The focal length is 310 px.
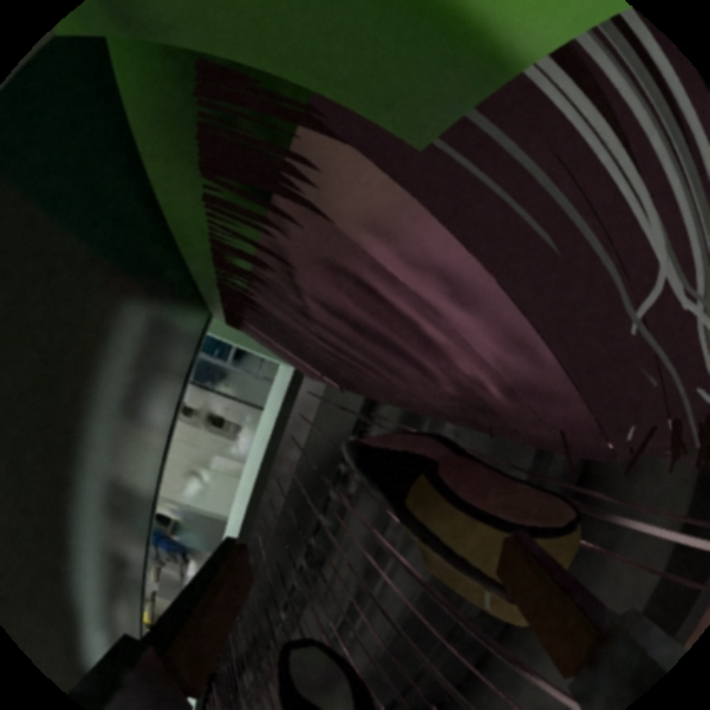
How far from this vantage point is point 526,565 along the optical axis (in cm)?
5.7

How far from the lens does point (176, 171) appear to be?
0.092 metres

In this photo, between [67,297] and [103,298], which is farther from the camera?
[103,298]

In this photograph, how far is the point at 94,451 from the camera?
0.532 ft

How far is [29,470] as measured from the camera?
75mm

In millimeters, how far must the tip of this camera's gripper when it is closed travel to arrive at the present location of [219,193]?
144

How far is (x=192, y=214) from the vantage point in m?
0.131

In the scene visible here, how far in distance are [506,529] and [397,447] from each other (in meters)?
0.141

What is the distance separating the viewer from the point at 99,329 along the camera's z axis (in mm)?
129

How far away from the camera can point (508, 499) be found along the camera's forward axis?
154mm

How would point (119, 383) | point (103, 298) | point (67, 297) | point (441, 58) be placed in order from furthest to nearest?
point (119, 383) → point (103, 298) → point (67, 297) → point (441, 58)

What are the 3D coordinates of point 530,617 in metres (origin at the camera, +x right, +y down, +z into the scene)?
(0.044, 0.066, 0.047)

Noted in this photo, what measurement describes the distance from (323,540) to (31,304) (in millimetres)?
958

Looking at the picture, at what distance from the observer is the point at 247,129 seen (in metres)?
0.065

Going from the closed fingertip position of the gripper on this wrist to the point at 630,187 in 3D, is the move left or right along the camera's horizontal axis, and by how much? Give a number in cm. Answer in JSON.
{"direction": "right", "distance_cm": 4.1}

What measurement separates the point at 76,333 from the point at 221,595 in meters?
0.134

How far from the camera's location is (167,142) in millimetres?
74

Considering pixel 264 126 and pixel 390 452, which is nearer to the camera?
pixel 264 126

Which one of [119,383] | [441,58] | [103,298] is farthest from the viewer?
[119,383]

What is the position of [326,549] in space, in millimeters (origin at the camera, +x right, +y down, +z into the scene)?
(-89, 610, 825)

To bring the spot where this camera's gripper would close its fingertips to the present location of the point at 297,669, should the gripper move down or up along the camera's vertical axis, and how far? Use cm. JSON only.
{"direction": "down", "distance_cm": 29.6}

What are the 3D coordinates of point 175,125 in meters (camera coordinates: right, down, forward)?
(-0.056, -0.071, 0.065)

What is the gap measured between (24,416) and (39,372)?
0.020 m

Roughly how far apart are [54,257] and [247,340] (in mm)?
711

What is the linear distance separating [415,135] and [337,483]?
2.968 feet

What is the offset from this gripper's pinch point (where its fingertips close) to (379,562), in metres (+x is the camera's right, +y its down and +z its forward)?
(0.048, 0.403, 0.505)

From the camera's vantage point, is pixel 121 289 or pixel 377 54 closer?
pixel 377 54
